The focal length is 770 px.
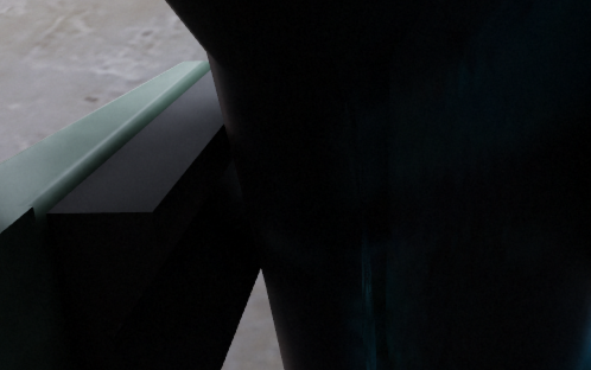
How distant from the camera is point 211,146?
2.80 inches

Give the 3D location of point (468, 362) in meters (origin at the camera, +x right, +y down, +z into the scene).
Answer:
(0.019, 0.020, 0.084)

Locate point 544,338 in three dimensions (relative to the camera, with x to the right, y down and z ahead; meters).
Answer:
(0.027, 0.017, 0.081)

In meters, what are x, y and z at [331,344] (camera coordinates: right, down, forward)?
(0.004, 0.017, 0.084)

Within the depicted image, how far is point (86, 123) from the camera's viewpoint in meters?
0.075

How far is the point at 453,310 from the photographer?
0.254 ft

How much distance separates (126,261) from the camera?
0.057m

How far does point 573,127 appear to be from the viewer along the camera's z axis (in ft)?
0.200

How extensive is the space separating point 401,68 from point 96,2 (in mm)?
433

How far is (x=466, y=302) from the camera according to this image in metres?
0.076

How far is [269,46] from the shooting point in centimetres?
5.8

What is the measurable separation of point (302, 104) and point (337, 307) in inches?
1.02

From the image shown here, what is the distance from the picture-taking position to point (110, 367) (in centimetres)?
6.0

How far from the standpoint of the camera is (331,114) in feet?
0.203
